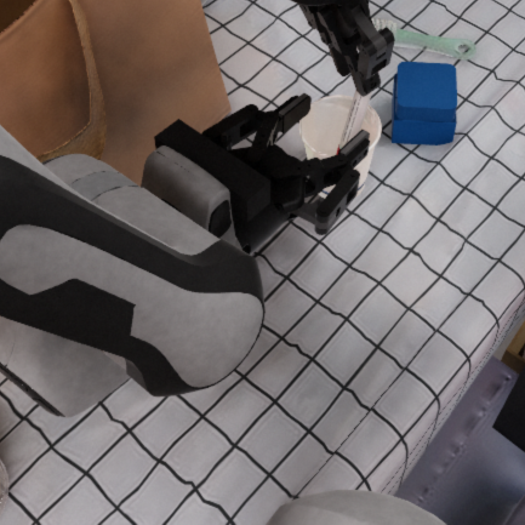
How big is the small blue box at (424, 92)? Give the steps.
Physical size: about 8.3 cm
Edge pixels: (424, 61), (424, 143)
Size in pixels = 143 - 61 = 82 px
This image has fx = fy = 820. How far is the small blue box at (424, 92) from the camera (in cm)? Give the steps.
Depth = focal length * physical size / size in pixels = 820 * 8.3 / 82 = 83.0 cm
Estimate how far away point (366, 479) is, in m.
0.670
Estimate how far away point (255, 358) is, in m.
0.720
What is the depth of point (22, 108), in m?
0.619
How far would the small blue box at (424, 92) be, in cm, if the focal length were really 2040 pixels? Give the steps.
Depth = focal length * physical size / size in pixels = 2040 * 8.3 / 82 = 206.5 cm
